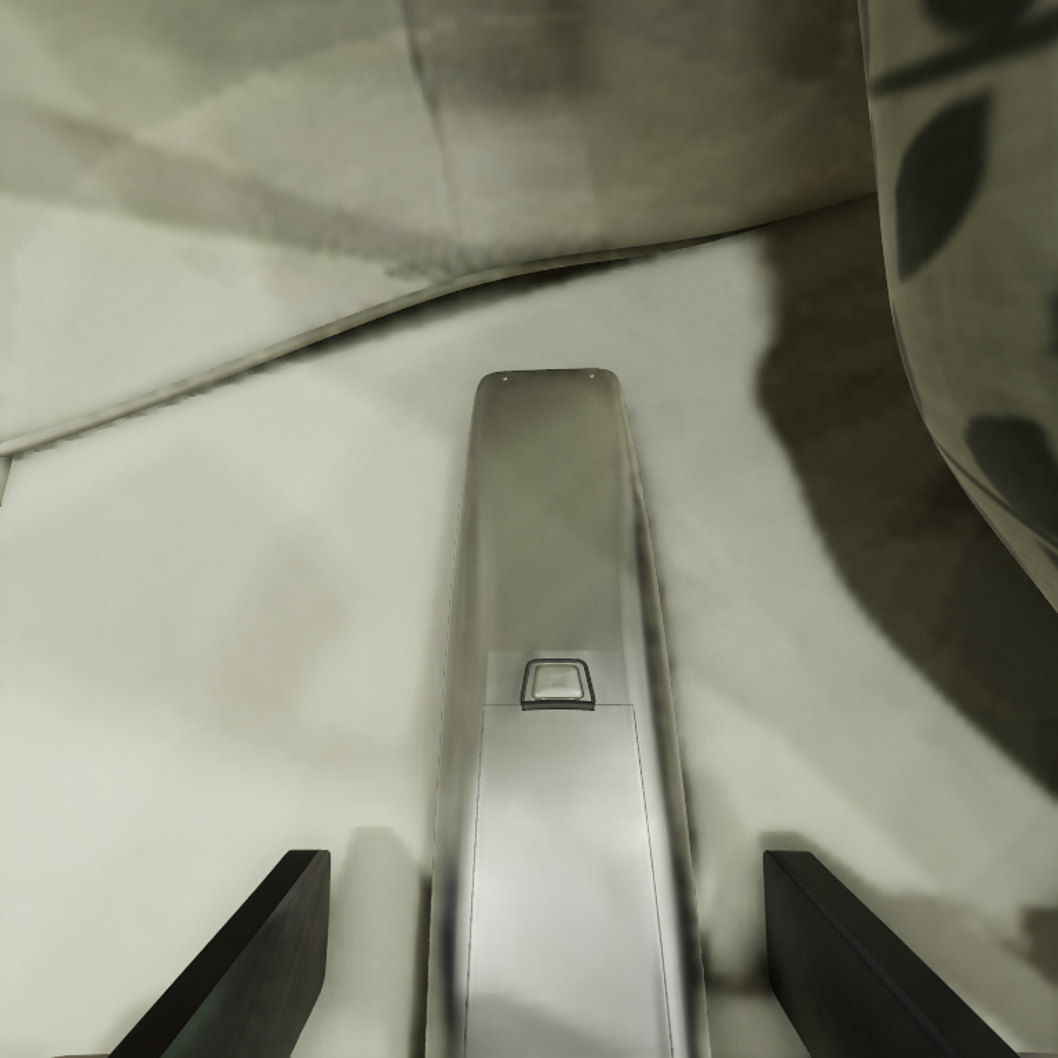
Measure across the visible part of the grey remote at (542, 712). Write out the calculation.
Real size ≈ 4.1 cm
Endpoints: (440, 712), (674, 712)
Apparent size = 674 − 440 = 234 px
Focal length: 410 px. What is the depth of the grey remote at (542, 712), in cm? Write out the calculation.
Distance = focal length × real size / apparent size = 410 × 4.1 / 234 = 7.2 cm
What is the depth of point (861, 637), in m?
0.09
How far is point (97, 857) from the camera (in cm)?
7.8
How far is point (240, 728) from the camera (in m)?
0.09
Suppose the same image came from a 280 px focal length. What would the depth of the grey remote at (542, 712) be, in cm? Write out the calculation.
Distance = focal length × real size / apparent size = 280 × 4.1 / 234 = 4.9 cm
